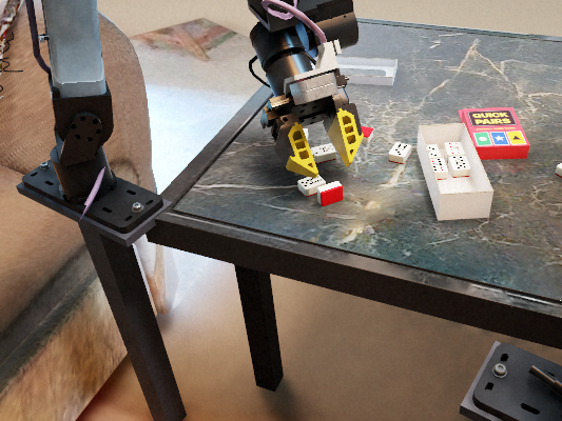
the surface at x=514, y=167 depth estimate: 76cm
the domino tile located at x=334, y=196 depth from viewpoint: 73cm
distance camera to the surface at x=492, y=419: 50cm
depth gap the surface at x=151, y=335 vs the white storage box located at x=472, y=204: 27cm
estimated 3D distance, the white storage box located at x=472, y=204 to the surface at x=514, y=167: 12cm
